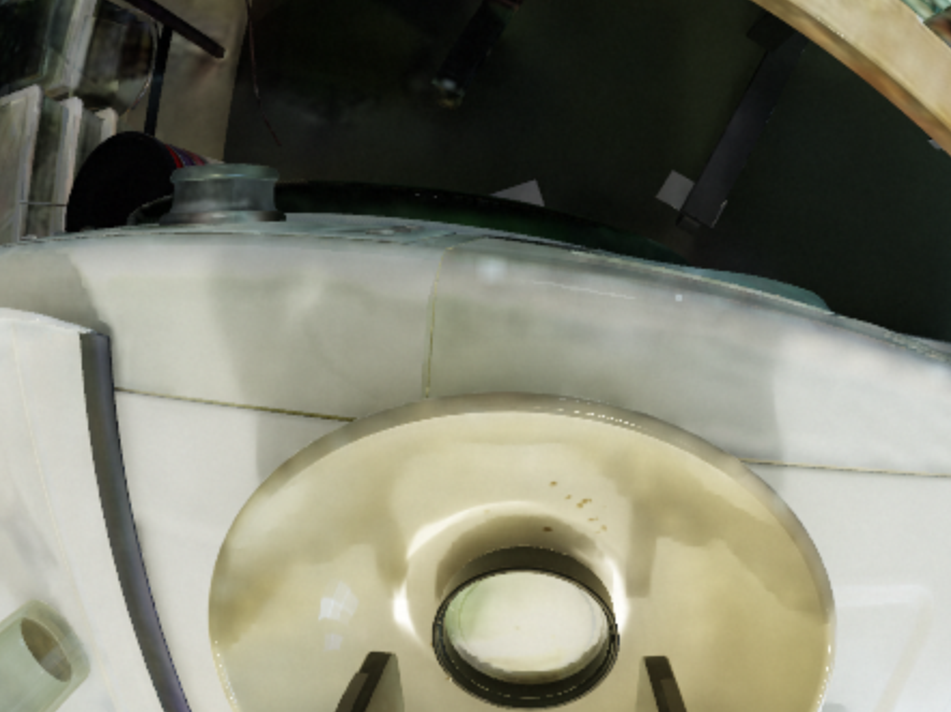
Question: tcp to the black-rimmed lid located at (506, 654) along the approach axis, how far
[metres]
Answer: roughly 0.02 metres

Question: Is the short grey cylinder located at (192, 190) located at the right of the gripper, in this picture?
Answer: no

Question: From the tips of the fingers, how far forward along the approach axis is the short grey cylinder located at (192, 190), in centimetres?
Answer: roughly 7 centimetres

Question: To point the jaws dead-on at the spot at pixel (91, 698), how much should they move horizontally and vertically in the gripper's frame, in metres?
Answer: 0.21 metres left, 0.08 metres down

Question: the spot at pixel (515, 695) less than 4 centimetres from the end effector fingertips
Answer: yes

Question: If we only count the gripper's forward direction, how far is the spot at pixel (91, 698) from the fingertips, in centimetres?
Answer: roughly 3 centimetres

